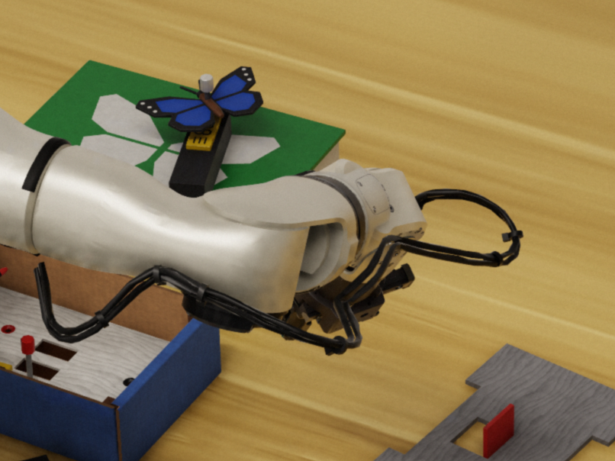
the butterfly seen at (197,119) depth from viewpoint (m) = 2.57
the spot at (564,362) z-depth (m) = 2.49
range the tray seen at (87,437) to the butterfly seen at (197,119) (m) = 0.29
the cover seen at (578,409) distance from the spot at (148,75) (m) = 0.53
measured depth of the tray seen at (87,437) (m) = 2.40
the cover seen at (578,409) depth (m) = 2.44
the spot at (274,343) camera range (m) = 2.52
